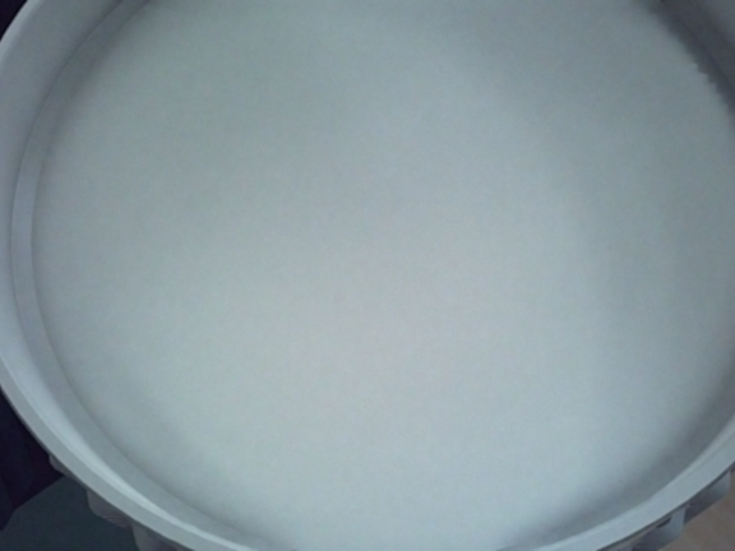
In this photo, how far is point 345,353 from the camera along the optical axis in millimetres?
48

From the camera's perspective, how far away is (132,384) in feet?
0.16

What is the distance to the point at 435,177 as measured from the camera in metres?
0.05

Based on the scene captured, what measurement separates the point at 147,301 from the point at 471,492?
2.5 centimetres

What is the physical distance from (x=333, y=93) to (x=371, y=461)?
0.03 m

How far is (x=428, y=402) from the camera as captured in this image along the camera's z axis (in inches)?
1.82

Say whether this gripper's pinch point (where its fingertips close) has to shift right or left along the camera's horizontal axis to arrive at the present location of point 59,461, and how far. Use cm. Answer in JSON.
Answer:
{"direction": "left", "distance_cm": 2.0}

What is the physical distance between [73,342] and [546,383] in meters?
0.03

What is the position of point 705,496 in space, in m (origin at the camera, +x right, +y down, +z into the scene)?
(0.020, 0.013, 0.043)

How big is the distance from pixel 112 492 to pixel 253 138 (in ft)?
0.09

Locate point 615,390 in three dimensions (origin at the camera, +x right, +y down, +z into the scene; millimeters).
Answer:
(16, 7, 46)

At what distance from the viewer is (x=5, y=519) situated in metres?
0.06

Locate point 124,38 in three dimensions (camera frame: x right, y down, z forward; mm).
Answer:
(-20, -19, 60)

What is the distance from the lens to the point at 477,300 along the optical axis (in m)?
0.05

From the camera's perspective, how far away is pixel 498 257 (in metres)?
0.05

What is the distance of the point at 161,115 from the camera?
0.185ft

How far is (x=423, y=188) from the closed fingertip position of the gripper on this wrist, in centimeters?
2.3

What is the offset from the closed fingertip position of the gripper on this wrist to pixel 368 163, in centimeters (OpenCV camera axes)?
(-0.3, -0.4, -2.2)

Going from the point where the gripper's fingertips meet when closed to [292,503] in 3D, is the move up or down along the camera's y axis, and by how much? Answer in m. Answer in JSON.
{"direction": "down", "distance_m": 0.017}

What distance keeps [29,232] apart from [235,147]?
16mm

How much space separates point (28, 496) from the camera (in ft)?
4.77
